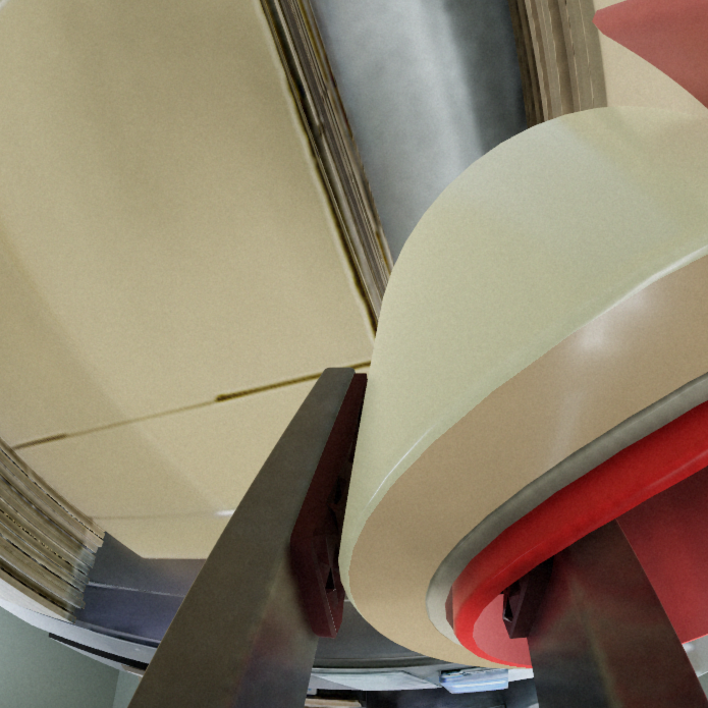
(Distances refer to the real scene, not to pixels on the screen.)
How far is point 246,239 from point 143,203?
66 mm

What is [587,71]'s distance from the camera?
0.128 meters

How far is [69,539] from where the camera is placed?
0.435 meters

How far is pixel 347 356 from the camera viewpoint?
267 millimetres

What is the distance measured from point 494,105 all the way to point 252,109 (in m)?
0.207

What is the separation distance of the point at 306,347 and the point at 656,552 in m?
0.225

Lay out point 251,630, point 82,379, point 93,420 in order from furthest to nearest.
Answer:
point 93,420 > point 82,379 > point 251,630

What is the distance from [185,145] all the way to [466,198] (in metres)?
0.193

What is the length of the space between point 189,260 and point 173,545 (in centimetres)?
42.4

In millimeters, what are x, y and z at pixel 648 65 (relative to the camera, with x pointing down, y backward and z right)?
(-114, -105, 107)

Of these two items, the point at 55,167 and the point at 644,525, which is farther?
the point at 55,167

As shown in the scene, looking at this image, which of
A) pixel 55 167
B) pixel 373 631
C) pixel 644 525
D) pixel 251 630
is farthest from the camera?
pixel 373 631

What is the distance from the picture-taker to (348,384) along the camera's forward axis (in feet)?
0.215

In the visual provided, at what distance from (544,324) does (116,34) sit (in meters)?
0.244

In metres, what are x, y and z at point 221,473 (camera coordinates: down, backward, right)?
(0.107, -0.362, -0.123)

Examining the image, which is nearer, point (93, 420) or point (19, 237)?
point (19, 237)

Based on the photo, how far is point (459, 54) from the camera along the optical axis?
259 millimetres

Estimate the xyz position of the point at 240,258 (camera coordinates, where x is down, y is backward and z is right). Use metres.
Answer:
(-0.053, -0.227, -0.064)

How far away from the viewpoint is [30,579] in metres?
0.358

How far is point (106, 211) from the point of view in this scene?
0.210 m

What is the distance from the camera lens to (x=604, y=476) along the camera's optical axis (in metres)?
0.025

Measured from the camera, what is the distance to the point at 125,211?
0.689 feet
